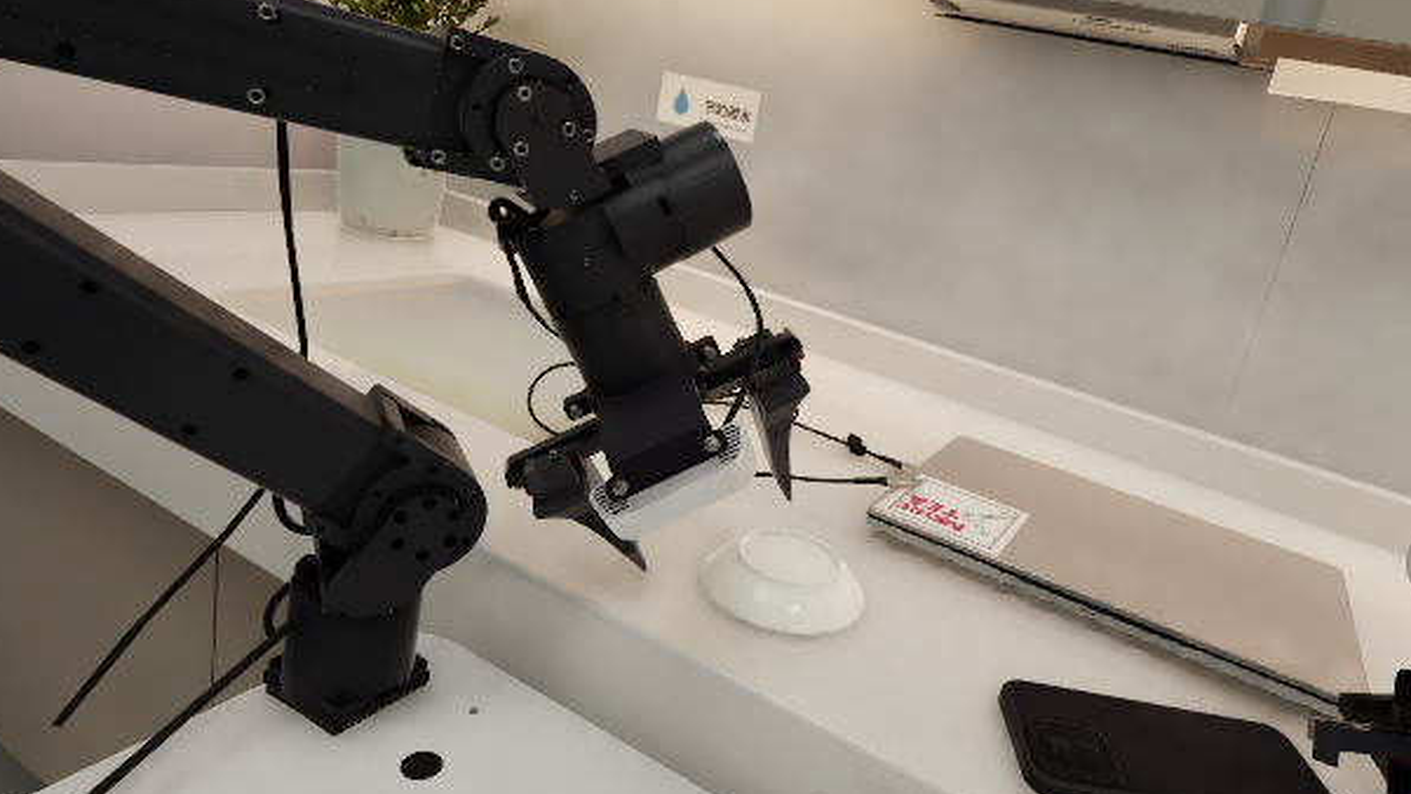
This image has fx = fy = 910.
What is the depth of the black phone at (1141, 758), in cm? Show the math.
Actual size: about 16.6 cm
Edge pixels: (1009, 735), (1330, 791)
Apparent size = sqrt((1330 - 1009)^2 + (791 - 735)^2) = 326 px
Depth = focal length * actual size / apparent size = 910 * 16.6 / 326 = 46.3 cm
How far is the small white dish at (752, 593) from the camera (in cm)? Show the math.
Actual size: about 9.3 cm
Edge pixels: (701, 581), (856, 581)
Apparent size = 856 - 701 = 155 px
Depth = focal length * actual size / apparent size = 910 * 9.3 / 155 = 54.6 cm
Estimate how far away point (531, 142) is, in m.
0.402
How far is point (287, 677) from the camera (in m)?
0.442
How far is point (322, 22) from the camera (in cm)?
35.9
